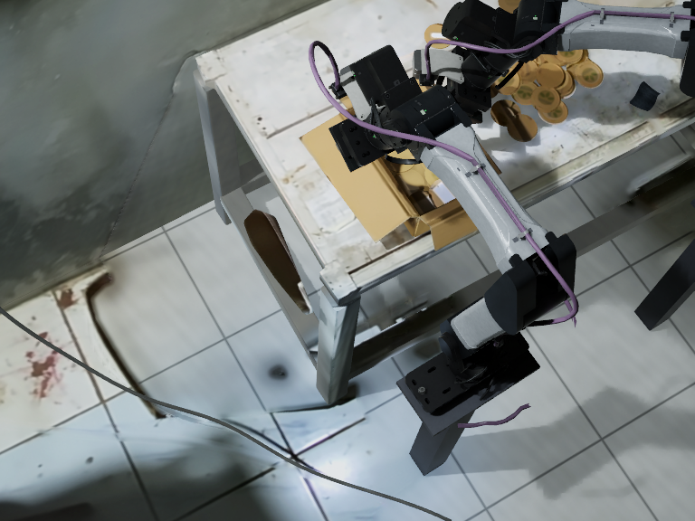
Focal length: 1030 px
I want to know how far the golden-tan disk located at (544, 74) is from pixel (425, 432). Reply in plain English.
Around 0.70 m.

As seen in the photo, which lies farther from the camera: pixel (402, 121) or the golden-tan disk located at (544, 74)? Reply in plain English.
The golden-tan disk located at (544, 74), it's more distant.

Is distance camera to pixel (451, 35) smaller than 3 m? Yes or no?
yes

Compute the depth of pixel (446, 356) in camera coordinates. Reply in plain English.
1.61 m.

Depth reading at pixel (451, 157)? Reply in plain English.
Estimated at 1.22 m.

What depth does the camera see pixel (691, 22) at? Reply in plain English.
That's 1.46 m.

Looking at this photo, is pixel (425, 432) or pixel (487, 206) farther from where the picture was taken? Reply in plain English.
The farther one is pixel (425, 432).

